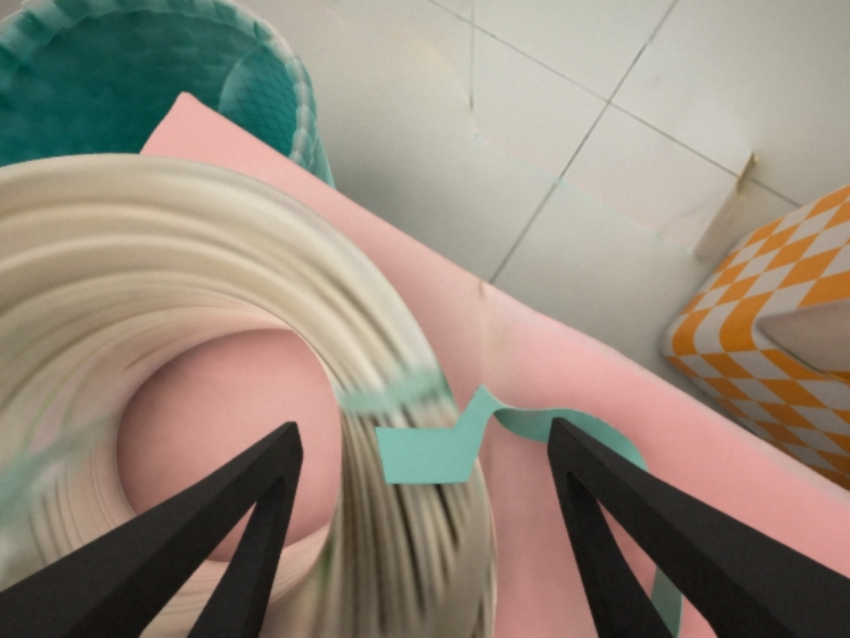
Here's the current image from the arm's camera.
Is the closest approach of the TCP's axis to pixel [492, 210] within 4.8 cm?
no
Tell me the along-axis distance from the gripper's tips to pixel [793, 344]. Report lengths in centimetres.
15.9 cm or so.
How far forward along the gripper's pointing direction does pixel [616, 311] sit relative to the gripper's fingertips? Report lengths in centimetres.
It's 33.5 cm.
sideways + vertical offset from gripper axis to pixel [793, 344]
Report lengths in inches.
The sideways and vertical offset from the gripper's axis to pixel [793, 344] is 11.4 in to the right and 2.5 in down.
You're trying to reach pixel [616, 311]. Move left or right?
The answer is right.
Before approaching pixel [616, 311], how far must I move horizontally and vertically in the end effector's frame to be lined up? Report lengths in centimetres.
Shift 24.8 cm to the right and 11.8 cm down.
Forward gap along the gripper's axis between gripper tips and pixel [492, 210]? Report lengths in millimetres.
415 mm forward.
